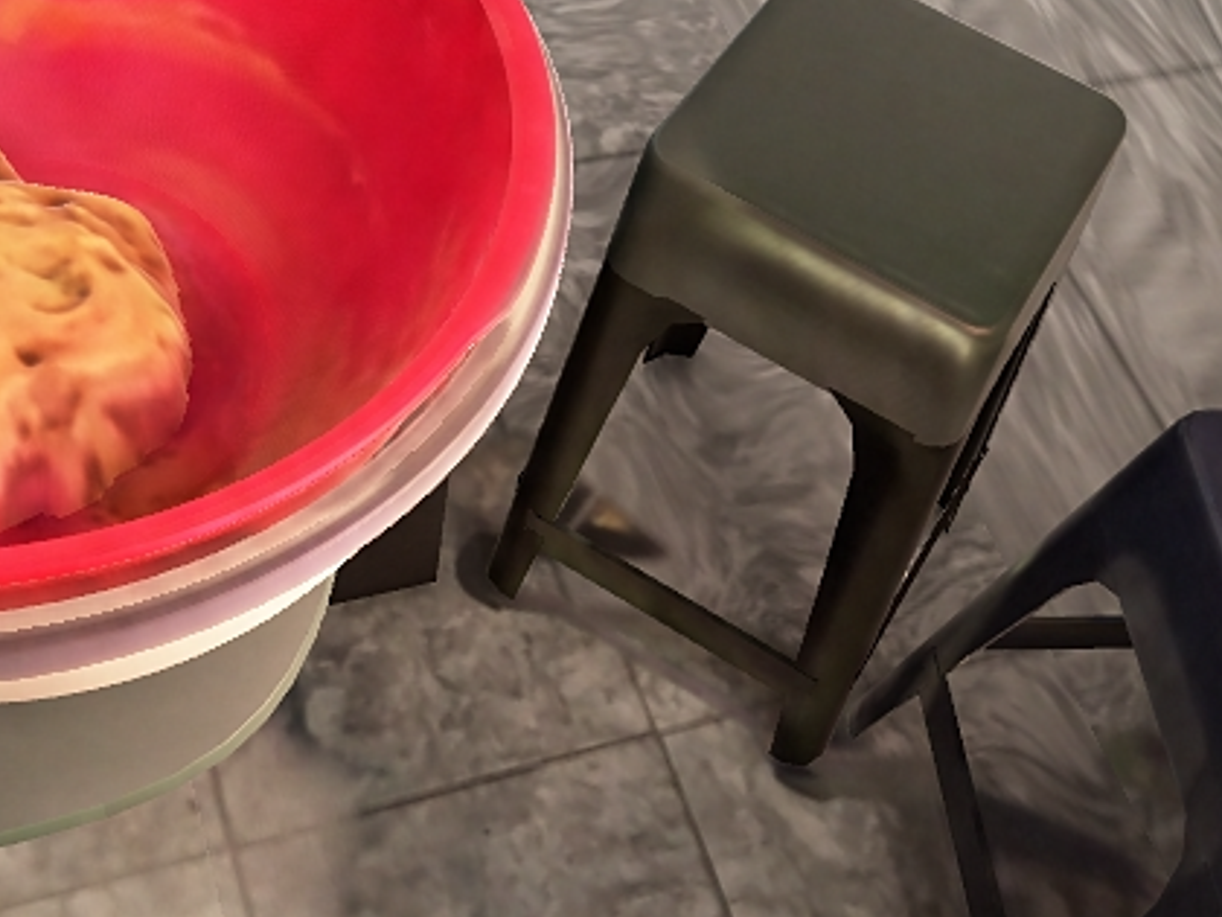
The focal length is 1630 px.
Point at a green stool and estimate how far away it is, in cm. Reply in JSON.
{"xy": [984, 170], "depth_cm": 96.5}
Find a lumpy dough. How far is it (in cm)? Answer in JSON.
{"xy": [59, 315], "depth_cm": 38.7}
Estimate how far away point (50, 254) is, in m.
0.40
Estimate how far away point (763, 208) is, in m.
0.92
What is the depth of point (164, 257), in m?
0.43
